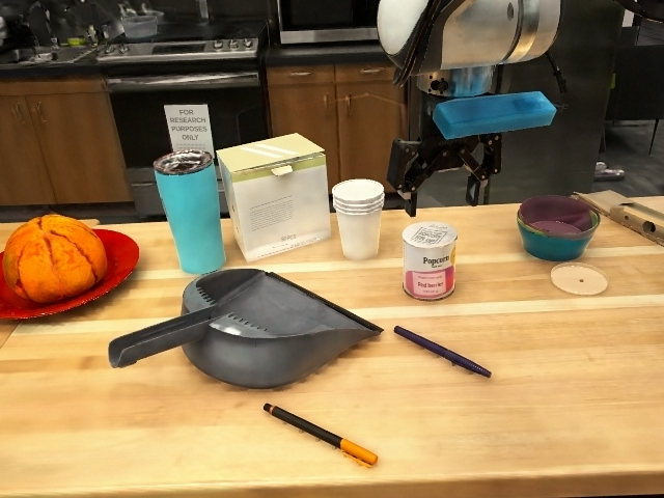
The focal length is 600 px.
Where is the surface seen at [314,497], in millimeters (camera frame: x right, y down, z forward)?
(-17, 250, 603)

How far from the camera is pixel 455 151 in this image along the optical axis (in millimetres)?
757

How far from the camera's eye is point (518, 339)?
0.763 m

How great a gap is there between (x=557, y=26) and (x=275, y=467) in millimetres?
514

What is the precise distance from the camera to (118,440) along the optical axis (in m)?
0.655

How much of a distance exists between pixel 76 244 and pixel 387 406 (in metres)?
0.511

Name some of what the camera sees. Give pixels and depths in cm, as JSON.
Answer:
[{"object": "orange pumpkin", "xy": [42, 258], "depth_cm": 84.1}, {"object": "purple bowl", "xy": [563, 224], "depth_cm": 97.0}, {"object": "turquoise tumbler", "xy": [197, 249], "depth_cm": 92.1}, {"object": "grey dustpan", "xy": [250, 340], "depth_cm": 68.0}, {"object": "lidded box", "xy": [289, 178], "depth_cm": 93.6}]

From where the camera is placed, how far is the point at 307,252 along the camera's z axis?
0.986 m

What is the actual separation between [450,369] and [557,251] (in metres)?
0.297

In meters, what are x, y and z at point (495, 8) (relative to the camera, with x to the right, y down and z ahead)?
(0.148, -0.217, 0.543)

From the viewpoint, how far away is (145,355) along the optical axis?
653 millimetres

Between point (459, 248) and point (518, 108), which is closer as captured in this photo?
point (518, 108)

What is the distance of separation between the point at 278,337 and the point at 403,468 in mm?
196

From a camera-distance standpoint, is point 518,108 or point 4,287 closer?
point 518,108

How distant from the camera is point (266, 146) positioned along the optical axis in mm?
970

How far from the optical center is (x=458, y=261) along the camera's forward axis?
0.933 meters

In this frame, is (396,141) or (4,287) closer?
(396,141)

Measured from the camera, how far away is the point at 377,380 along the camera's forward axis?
0.713m
